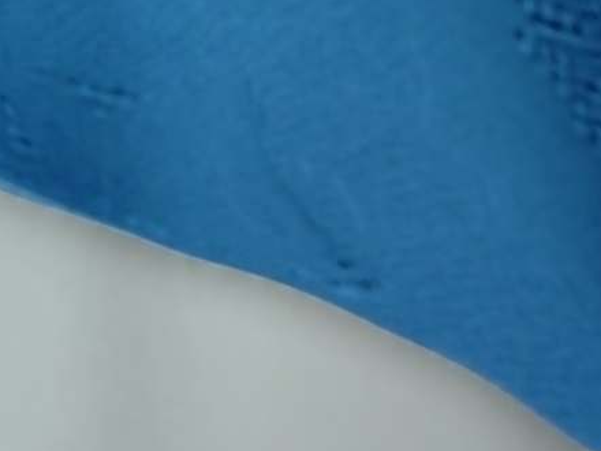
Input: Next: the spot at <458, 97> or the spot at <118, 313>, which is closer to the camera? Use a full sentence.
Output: Looking at the spot at <458, 97> and the spot at <118, 313>, the camera sits closer to the spot at <458, 97>.
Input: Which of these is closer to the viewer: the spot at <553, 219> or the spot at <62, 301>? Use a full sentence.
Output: Between the spot at <553, 219> and the spot at <62, 301>, the one more in the foreground is the spot at <553, 219>.
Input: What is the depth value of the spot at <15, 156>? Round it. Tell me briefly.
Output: The depth of the spot at <15, 156> is 15 cm.
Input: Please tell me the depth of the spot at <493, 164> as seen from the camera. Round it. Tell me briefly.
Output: The scene depth at the spot at <493, 164> is 14 cm.
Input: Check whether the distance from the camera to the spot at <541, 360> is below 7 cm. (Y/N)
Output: N
